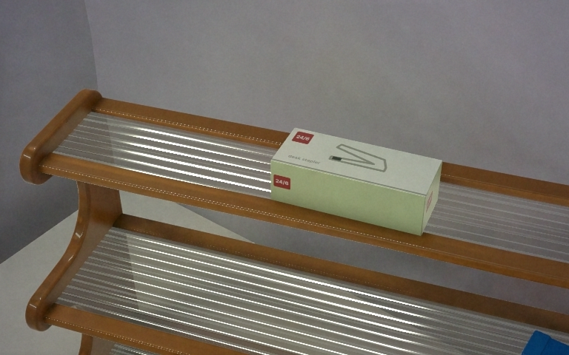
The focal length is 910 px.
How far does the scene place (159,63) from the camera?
1.055m

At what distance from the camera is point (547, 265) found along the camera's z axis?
62.7 centimetres

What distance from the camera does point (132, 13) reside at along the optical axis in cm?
103.8

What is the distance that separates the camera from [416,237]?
2.141ft

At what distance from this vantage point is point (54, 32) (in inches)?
41.77

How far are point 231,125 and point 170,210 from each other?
398 millimetres

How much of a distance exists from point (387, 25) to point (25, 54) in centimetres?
45.4

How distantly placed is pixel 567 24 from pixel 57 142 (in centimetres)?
41.6

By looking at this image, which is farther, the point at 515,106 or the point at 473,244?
the point at 515,106

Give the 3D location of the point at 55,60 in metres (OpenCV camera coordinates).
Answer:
(-0.272, -0.139, 1.076)

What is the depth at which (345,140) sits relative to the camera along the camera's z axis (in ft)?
2.270

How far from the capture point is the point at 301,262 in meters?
0.828

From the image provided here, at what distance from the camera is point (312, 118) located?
930 mm

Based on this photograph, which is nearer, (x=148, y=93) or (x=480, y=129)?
(x=480, y=129)

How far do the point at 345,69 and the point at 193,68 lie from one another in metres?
0.226

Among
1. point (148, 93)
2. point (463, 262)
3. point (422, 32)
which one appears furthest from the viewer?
point (148, 93)

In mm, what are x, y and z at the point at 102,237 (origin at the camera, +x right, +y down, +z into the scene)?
(-173, 57, 860)

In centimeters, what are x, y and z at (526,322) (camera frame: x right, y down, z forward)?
(20.5, 12.3, 76.9)

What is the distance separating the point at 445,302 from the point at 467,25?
9.39 inches

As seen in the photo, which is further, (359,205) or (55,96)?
(55,96)

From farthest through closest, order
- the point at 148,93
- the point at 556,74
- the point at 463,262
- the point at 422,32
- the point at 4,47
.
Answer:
the point at 148,93, the point at 4,47, the point at 422,32, the point at 556,74, the point at 463,262

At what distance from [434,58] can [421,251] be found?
21.0 centimetres

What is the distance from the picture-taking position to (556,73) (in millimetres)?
710
